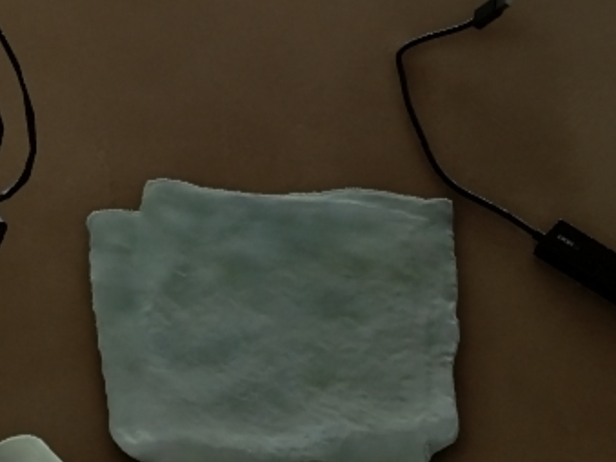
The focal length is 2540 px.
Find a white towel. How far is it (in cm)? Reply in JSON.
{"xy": [198, 379], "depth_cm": 155.8}
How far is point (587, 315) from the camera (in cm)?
160.3
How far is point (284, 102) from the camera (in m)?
1.707
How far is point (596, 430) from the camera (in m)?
1.551
